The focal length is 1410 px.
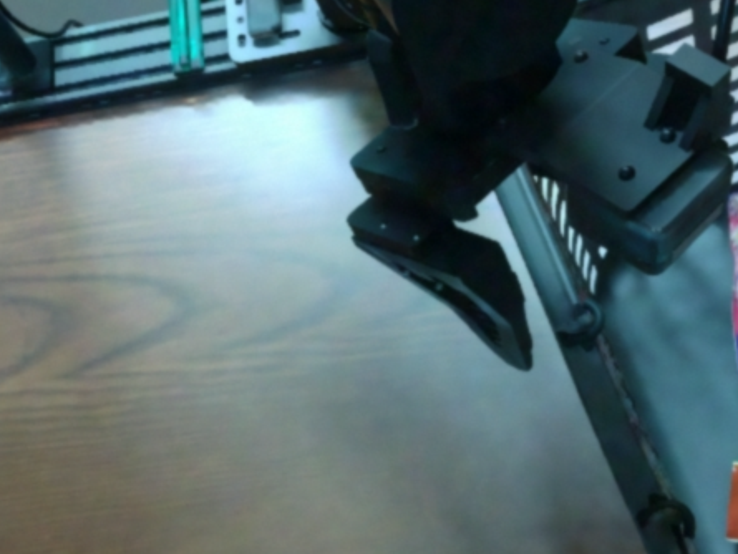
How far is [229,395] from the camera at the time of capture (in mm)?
962

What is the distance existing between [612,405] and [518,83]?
19.1 cm

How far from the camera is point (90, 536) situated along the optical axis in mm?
948

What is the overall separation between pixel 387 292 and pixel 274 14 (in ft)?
0.708

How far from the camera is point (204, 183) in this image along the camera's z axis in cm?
102.6

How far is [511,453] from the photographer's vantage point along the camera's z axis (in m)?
0.904

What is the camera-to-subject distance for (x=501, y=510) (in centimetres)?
89.2

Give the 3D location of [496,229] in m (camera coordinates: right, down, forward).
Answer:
(0.087, -0.032, 0.963)

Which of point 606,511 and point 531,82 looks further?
point 606,511

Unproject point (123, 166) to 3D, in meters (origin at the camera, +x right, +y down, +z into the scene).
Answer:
(-0.179, -0.080, 1.046)

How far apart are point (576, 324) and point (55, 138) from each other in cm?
55.9

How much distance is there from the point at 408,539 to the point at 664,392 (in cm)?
18.9

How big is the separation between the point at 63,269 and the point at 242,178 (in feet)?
0.474

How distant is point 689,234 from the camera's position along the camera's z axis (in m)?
0.460

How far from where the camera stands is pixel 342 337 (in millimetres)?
959

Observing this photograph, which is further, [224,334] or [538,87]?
[224,334]

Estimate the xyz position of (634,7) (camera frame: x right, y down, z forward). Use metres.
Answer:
(0.133, -0.135, 0.704)

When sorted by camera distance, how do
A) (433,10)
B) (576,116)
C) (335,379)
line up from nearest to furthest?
(433,10), (576,116), (335,379)

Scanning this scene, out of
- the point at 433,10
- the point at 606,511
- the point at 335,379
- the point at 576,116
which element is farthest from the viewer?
the point at 335,379

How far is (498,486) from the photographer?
89.8 centimetres

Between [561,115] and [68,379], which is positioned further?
[68,379]

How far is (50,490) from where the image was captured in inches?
38.06

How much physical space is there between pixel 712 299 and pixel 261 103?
36.3 cm
